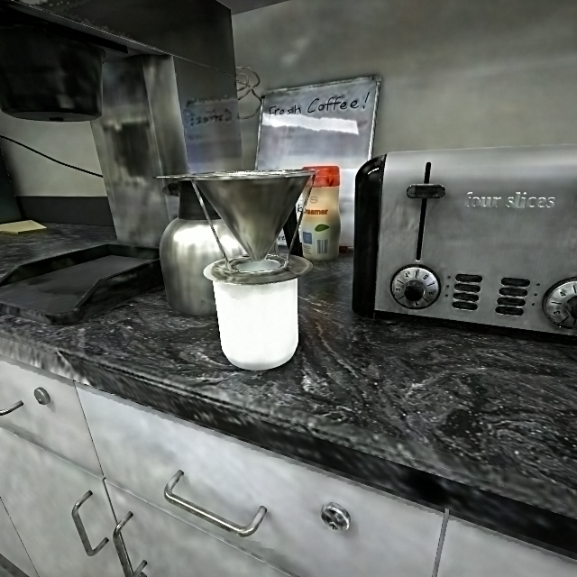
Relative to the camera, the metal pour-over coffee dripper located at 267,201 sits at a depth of 24.3 centimeters.
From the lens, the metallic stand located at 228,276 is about 27.4 centimeters away.
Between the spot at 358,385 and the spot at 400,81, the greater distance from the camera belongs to the spot at 400,81.
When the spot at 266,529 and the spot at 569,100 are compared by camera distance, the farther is the spot at 569,100.
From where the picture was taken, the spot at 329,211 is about 60.2 centimeters away.
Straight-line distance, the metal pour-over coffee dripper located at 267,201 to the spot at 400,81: 60.1 centimeters.
